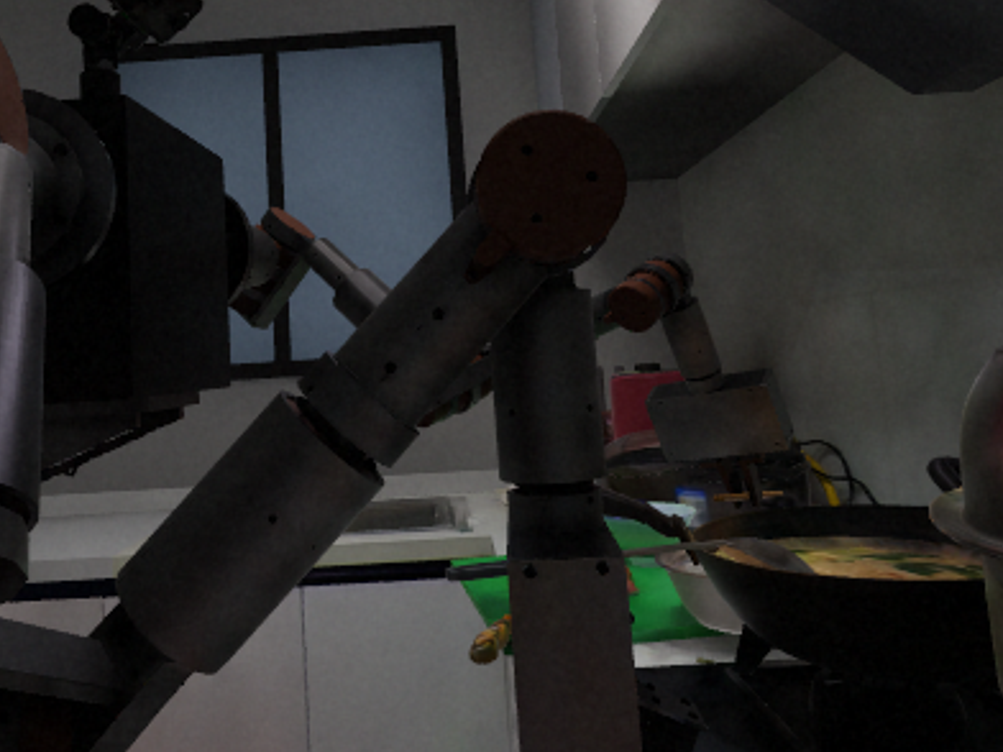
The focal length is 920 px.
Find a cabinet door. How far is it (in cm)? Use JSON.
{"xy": [369, 671], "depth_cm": 182.6}
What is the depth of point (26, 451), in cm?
39.6
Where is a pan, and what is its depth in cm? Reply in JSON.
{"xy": [953, 638], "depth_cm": 69.3}
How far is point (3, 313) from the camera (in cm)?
42.5
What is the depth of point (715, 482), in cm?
152.3
